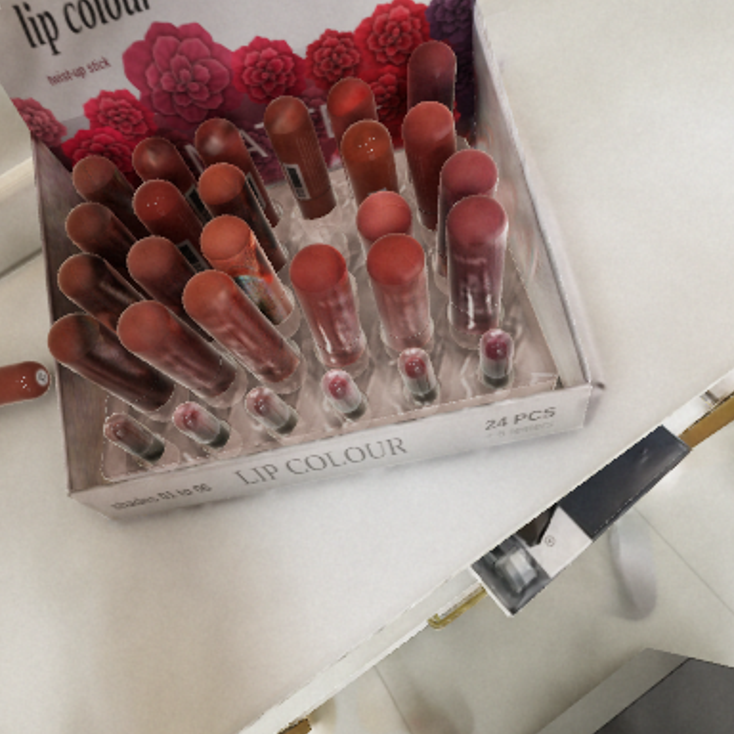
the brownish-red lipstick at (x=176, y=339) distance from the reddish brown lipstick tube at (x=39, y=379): 13.0 centimetres
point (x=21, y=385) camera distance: 25.8 centimetres
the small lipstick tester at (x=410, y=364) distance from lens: 18.8 centimetres
